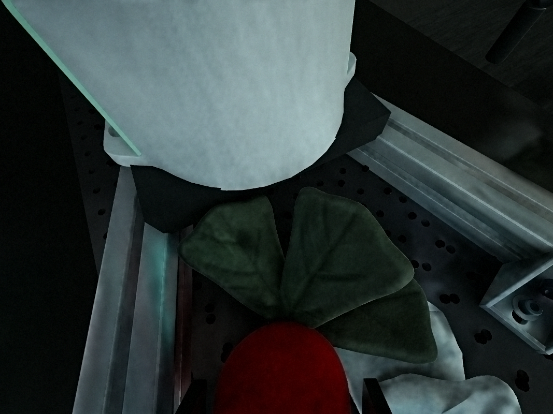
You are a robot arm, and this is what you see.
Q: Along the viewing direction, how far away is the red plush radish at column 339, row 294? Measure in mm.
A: 105
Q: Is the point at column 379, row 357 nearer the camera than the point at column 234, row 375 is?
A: no
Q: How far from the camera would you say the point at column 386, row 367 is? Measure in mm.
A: 128
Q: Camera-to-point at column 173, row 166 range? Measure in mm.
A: 132
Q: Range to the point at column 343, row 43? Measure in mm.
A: 116
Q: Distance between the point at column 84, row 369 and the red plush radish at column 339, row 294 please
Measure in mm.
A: 130
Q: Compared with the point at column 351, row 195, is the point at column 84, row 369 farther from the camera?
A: no
